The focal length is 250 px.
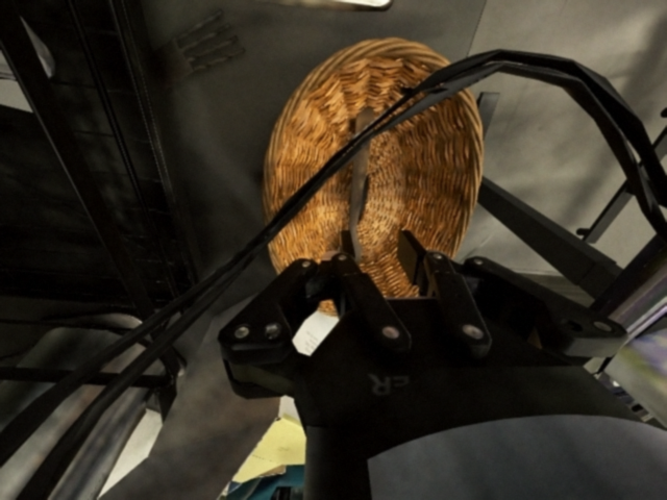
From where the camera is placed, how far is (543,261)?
1.413 metres

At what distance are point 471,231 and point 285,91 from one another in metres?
1.336

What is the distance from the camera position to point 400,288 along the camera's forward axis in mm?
252

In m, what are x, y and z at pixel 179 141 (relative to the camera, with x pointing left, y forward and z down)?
(0.131, 0.209, -0.093)

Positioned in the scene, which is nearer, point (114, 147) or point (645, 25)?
point (114, 147)

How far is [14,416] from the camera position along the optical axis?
240 millimetres

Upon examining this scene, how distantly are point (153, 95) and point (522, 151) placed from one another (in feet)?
4.345

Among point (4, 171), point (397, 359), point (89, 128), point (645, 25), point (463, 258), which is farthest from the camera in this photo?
point (463, 258)

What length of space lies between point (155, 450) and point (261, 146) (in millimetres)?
284

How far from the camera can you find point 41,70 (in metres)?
0.084

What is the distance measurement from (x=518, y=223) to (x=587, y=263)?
0.207 m

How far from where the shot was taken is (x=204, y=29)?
16.7 cm

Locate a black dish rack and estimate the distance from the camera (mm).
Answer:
[67,150], 95 mm

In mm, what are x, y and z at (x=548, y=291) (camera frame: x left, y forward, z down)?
(-88, 100, 17)

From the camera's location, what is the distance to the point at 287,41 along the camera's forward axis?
17.1cm

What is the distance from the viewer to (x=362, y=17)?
164 mm

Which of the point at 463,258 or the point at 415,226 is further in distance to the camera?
the point at 463,258

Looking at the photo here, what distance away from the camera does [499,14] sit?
31.36 inches
